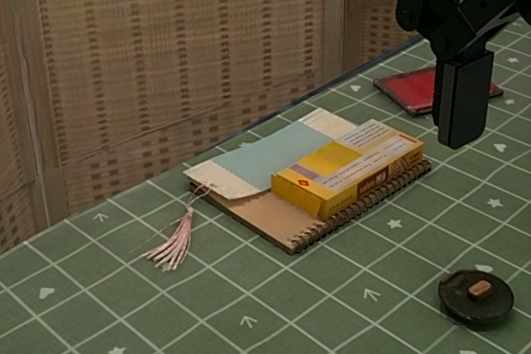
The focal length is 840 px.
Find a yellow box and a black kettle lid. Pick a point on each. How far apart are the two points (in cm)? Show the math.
Yellow box: pixel (311, 175), depth ≈ 80.6 cm
Black kettle lid: pixel (456, 289), depth ≈ 68.1 cm
Gap in the image plane ≈ 13.1 cm
Depth gap = 80.6 - 68.1 = 12.5 cm
Total distance = sqrt(gap in the image plane^2 + depth gap^2) = sqrt(13.1^2 + 12.5^2) = 18.1 cm
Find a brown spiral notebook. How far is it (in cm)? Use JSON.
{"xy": [294, 228], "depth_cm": 77.3}
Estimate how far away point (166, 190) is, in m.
0.854
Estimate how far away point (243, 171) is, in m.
0.852
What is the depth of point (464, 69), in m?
0.320
